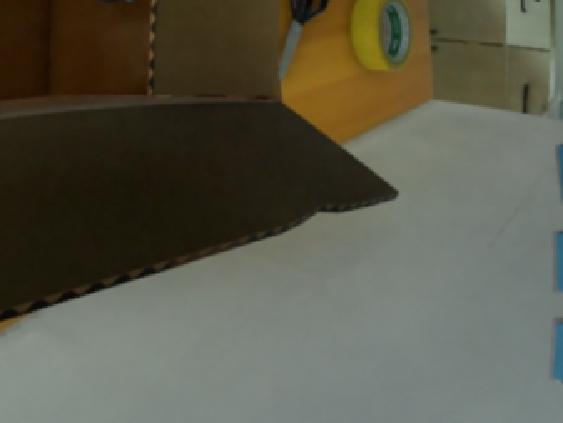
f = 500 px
3D dist the black handled scissors @ <303, 10> to the spot at <537, 10> - 49 inches.
d_depth(the spot at <537, 10>, the black handled scissors @ <303, 10>) - 34 inches.
the spot at <34, 281> z distance from camera - 3 inches.
